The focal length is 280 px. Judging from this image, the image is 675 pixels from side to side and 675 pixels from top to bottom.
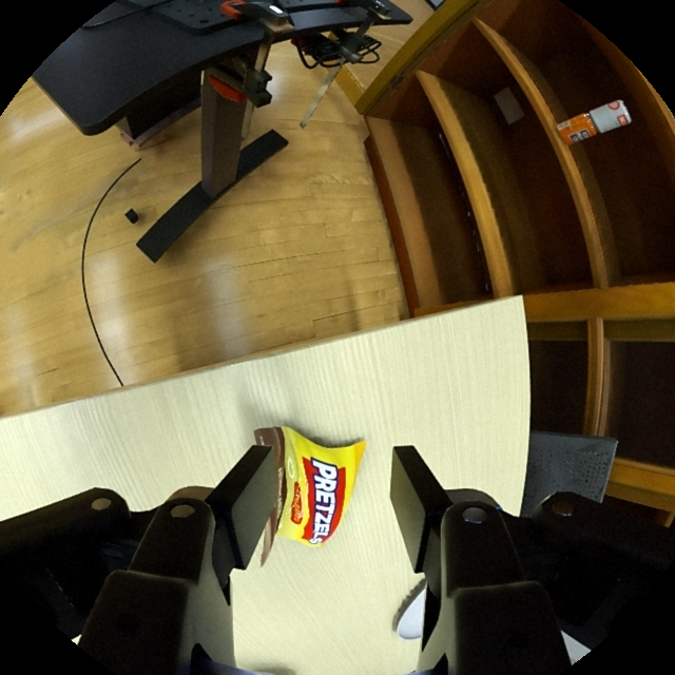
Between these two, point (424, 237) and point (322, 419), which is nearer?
point (322, 419)

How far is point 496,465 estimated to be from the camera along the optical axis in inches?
13.06

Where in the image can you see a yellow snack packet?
(315,485)

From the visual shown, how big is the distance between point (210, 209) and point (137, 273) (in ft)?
1.07

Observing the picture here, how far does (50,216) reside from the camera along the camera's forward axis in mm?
545

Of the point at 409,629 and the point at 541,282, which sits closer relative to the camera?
the point at 409,629

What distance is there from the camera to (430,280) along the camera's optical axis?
1016 millimetres

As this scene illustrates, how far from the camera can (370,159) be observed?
1.05 m

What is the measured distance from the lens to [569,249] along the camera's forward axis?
0.74m

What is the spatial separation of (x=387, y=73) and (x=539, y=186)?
70.3 cm

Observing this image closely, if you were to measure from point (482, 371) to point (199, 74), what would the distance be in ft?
3.68

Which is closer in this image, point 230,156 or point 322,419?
point 322,419

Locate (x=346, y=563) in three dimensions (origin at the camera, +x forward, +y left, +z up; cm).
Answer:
(23.2, -1.0, -24.6)

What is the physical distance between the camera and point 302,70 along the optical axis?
0.93 meters

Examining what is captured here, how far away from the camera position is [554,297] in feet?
1.59

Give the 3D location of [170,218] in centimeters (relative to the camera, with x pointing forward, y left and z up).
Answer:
(67.5, 50.0, 35.5)

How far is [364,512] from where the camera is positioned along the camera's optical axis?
0.786ft

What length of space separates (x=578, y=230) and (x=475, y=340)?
0.88 m

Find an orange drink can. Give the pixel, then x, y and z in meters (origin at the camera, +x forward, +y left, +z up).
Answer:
(569, 130), at (0.351, -0.538, 0.482)
